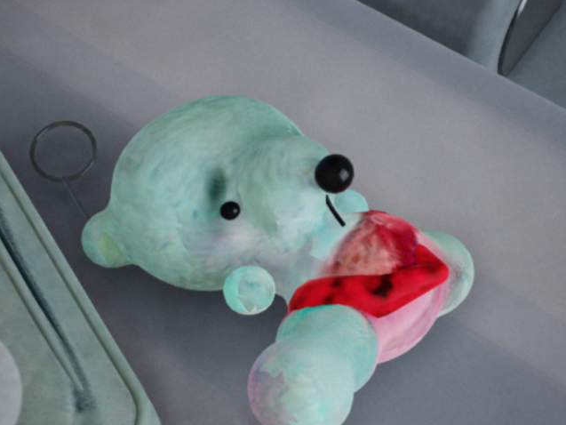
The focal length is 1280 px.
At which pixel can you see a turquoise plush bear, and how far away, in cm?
(382, 285), 32.3 cm

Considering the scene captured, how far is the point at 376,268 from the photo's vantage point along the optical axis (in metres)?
0.326

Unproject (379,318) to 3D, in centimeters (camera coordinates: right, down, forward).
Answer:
(2.5, 2.7, 32.5)

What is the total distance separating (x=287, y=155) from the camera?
332mm

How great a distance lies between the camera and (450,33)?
78.2 cm

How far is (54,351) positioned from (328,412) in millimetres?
71

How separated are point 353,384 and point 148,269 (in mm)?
73

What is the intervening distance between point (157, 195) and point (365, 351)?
0.228ft

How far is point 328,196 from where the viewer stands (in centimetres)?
33.5

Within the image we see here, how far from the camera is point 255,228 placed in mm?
338

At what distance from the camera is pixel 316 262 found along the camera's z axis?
13.10 inches

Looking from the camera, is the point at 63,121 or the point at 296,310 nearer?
the point at 296,310

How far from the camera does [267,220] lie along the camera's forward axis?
0.335m

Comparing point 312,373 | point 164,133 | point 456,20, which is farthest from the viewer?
point 456,20

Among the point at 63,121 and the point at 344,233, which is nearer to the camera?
the point at 344,233

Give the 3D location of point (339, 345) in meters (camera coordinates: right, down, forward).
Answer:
(0.014, 0.032, 0.313)

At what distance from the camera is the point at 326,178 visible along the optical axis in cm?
32.4

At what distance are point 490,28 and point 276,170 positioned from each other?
1.550 ft
